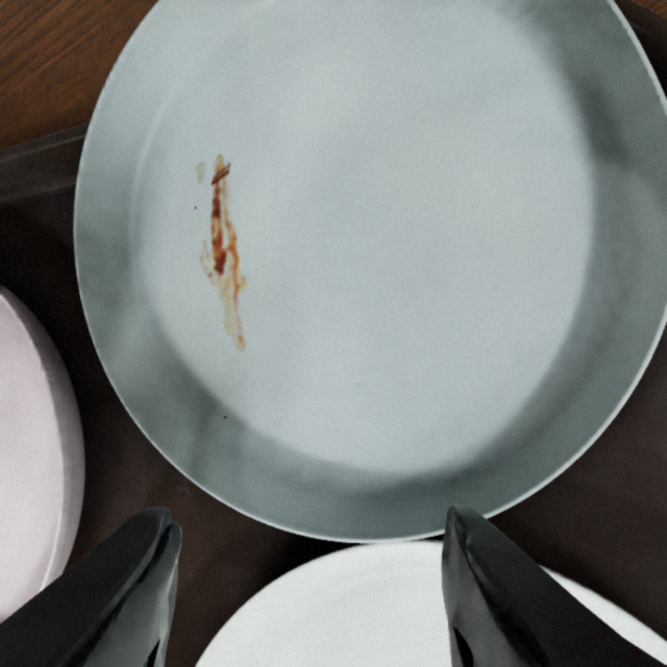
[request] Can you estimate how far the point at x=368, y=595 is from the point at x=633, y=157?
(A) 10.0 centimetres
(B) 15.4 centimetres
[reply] B
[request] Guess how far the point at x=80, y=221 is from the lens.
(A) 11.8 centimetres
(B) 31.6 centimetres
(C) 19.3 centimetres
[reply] C
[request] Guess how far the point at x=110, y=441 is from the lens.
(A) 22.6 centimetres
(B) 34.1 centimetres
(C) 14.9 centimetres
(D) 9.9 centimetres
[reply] A
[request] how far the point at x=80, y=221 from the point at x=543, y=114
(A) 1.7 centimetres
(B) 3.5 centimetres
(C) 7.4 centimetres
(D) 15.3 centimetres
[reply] D
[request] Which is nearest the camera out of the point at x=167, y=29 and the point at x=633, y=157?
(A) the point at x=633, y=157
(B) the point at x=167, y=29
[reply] A
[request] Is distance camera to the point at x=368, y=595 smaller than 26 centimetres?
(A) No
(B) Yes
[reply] B
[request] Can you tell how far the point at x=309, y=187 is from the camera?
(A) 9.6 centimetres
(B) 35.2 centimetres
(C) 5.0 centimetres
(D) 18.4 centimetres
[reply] D
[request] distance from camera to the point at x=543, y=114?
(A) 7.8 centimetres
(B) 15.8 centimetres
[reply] B
